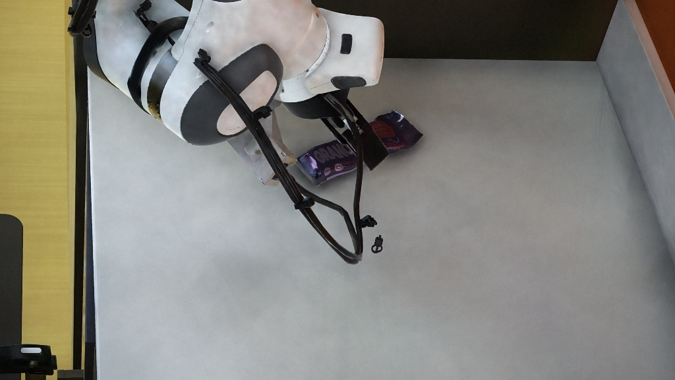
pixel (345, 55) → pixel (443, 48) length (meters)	0.36
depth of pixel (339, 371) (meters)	1.38
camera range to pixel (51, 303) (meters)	2.47
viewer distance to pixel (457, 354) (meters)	1.42
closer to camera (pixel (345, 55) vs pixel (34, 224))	pixel (345, 55)
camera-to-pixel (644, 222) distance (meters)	1.57
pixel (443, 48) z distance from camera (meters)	1.70
